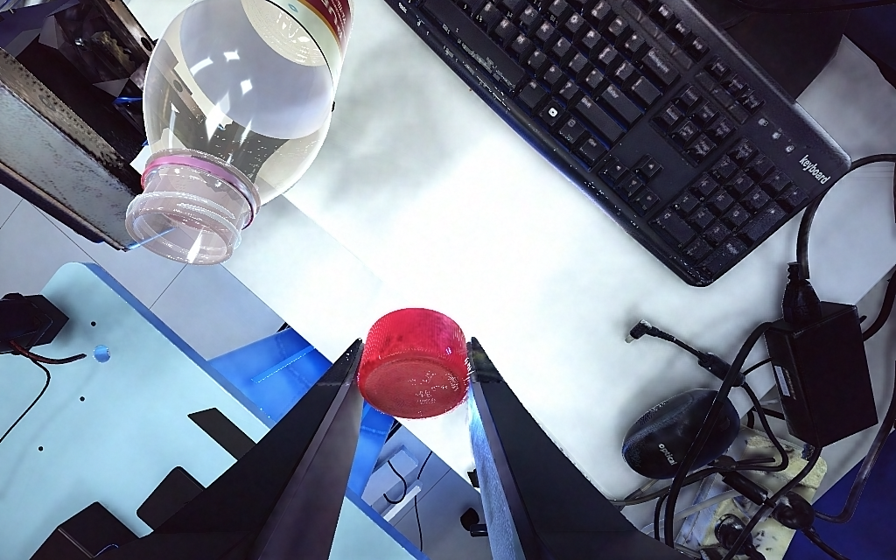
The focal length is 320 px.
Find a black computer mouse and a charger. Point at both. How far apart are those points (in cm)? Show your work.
Black computer mouse: pixel (660, 443), depth: about 28.4 cm
Charger: pixel (805, 385), depth: about 28.1 cm
Offset across the image: about 13.7 cm
Depth offset = 28.4 - 28.1 = 0.3 cm
Distance = sqrt(offset across the image^2 + depth offset^2) = sqrt(13.7^2 + 0.3^2) = 13.7 cm
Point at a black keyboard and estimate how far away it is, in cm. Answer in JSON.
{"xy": [675, 155], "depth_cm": 27.2}
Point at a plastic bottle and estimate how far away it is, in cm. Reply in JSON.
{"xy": [237, 152], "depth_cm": 10.3}
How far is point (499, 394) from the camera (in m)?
0.080
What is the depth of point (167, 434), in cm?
41.6
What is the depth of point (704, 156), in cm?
26.6
